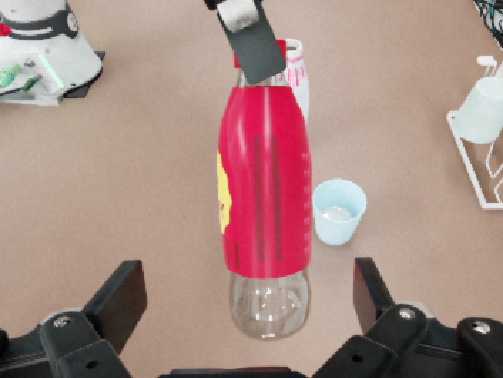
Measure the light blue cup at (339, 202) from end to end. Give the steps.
Actual size ≈ 9.9 cm
Edge pixels: (339, 179), (339, 244)
Size in pixels = 244 - 179 = 65 px
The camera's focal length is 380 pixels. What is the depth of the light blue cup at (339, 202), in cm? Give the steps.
Distance = focal length × actual size / size in pixels = 380 × 9.9 / 65 = 57.9 cm
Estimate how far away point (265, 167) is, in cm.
20.2
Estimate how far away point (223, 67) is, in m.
0.873
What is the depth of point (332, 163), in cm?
69.8
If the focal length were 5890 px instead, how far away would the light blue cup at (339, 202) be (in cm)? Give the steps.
Distance = focal length × actual size / size in pixels = 5890 × 9.9 / 65 = 897.1 cm
